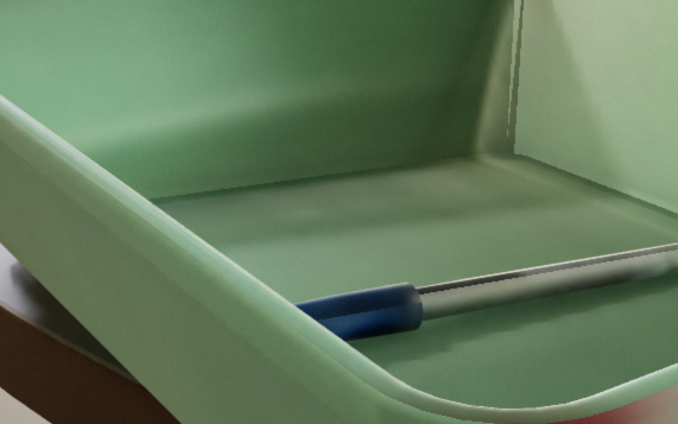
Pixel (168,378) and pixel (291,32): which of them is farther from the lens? Pixel (291,32) lies farther out.
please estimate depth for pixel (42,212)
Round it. It's 28 cm away.
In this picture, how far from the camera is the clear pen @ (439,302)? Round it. Around 30 cm.
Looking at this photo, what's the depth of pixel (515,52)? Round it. Approximately 46 cm.
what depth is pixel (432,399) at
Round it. The depth is 14 cm.
